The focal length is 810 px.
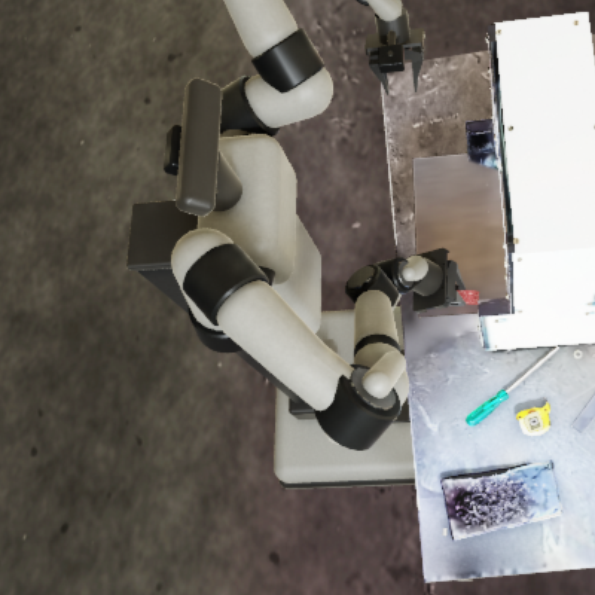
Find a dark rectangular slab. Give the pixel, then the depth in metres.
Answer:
(540, 496), 1.393 metres

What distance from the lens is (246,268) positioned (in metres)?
0.984

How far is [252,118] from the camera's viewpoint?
3.877 feet

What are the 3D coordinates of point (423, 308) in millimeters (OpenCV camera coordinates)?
(206, 18, 1318)

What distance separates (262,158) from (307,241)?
0.289 metres

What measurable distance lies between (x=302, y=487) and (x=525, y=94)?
1.376 meters

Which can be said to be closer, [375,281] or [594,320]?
[375,281]

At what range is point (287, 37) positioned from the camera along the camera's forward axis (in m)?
1.130

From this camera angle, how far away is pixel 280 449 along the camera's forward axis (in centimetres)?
217.3

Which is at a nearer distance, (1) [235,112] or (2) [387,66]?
(1) [235,112]

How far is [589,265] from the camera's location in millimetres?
1122

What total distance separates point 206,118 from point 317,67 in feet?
0.713

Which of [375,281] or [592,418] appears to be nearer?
[375,281]

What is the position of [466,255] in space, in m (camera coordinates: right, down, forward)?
(0.306, -0.077, 1.448)

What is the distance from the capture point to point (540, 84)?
45.90 inches

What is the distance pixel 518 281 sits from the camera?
118.4 cm

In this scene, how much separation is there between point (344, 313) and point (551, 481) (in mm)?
966

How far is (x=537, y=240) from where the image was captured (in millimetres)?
1084
